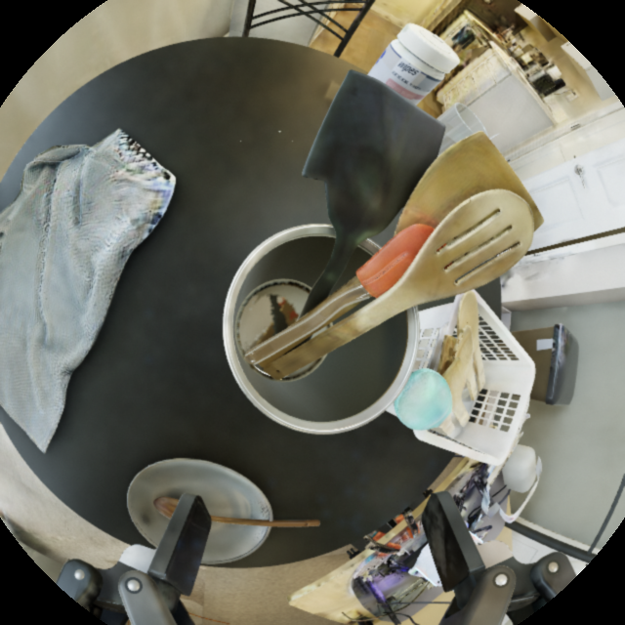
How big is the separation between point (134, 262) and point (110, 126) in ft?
0.86

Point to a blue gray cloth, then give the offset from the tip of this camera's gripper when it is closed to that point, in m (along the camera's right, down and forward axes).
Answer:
(106, 216), offset (-0.266, -0.196, 0.154)

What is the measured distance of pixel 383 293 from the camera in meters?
0.19

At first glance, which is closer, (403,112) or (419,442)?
(403,112)

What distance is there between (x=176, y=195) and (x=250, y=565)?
58.1 centimetres

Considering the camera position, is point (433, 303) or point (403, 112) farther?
point (433, 303)

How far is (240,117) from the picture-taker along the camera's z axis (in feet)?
1.05

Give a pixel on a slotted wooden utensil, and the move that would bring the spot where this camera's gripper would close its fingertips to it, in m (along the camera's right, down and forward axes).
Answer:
[437, 278], offset (0.085, -0.096, 0.077)

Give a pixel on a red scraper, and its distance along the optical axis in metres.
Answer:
[399, 260], 0.170 metres

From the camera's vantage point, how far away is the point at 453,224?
137 millimetres

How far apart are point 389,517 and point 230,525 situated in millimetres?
283

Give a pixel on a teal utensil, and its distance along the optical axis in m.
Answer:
(432, 406), 0.210 m

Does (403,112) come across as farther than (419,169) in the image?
No

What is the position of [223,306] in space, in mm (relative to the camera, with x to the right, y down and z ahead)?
(-108, -8, 299)

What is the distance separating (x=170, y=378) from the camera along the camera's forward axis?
0.27m

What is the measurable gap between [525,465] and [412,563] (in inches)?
14.39

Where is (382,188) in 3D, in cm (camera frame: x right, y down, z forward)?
(4.6, -8.2, 15.3)

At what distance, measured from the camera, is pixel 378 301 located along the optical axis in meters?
0.19

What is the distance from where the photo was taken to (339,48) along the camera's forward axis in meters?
0.67

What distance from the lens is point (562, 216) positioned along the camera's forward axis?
95.4cm

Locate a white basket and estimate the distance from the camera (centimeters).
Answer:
(494, 450), 32.6 centimeters

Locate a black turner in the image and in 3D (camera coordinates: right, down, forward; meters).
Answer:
(361, 158), at (0.031, -0.097, 0.141)

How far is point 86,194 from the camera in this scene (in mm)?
219
